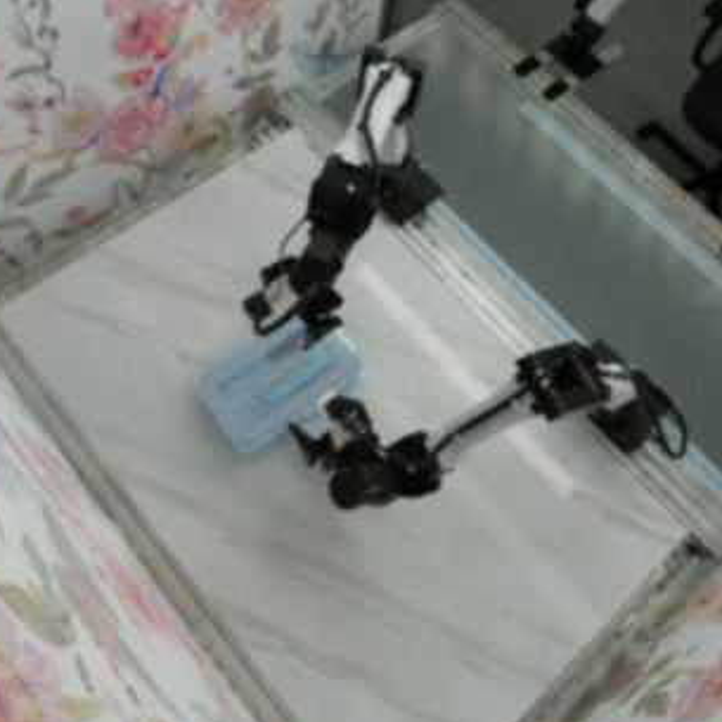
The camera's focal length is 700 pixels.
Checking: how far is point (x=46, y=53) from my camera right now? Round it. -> 3 feet
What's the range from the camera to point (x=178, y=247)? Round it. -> 4 feet
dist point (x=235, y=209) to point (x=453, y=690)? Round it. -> 3 feet
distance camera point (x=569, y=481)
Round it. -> 4 feet
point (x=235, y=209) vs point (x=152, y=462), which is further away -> point (x=235, y=209)
